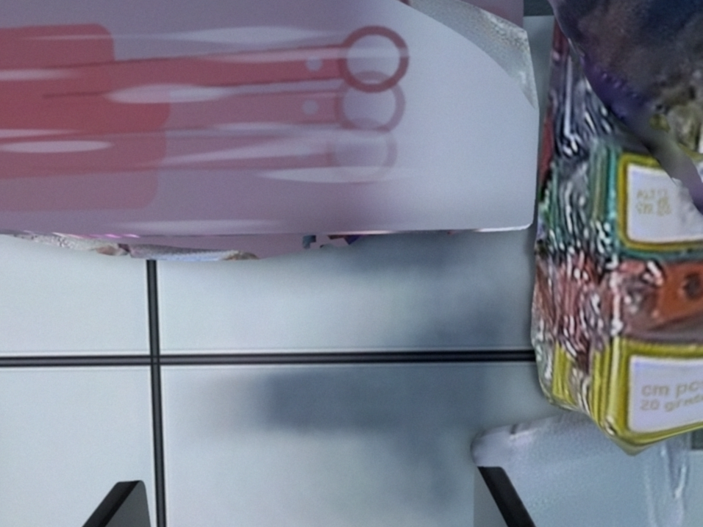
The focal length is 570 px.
How far left/right must the TCP travel to sit in line with the bagged spatulas at pixel [201, 115], in cm? Leave out the unit. Positive means right.
Answer: -6.0
What vertical offset, in the gripper frame, lies between point [370, 127] and the gripper's approach axis, in cm? Leave out the unit. Use signs: + is up.
Answer: +11.4
Which way is point [370, 127] from the fingertips, left or right, and how far, in cm? Leave out the unit. Use signs: + is right.
Answer: +2.1
